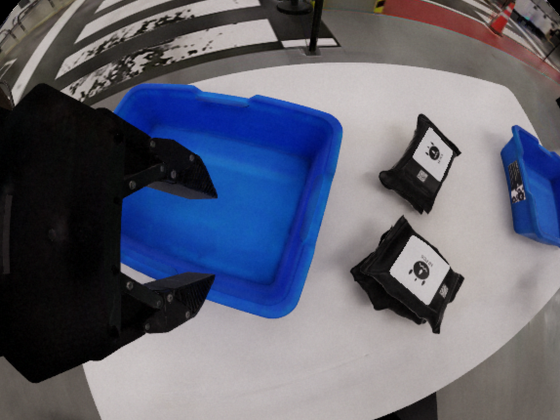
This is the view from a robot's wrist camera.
- Test item: indicate whether the black packet at (430,145) is located left or right of the gripper.
- Right
- Estimate the sideways and vertical offset of the spot at (354,362) from the gripper's line of sight.
- Right: 14.5 centimetres; down: 16.6 centimetres
- Where does the spot at (258,261) sit, left or right, with respect to the gripper?
- Right
- Can you tell me the distance from the gripper's fingers to the spot at (218,364)?
- 18.4 centimetres
- Please tell me the depth of the black packet at (430,145) as seen from the camera.
- 27.9 centimetres
- Robot, how far forward along the gripper's pointing direction is the spot at (258,261) from your fingertips?
- 10.8 centimetres
- Based on the wrist camera, what up or down move of the end effector aligns it with the black packet at (430,145)?
- Up: 12.6 centimetres
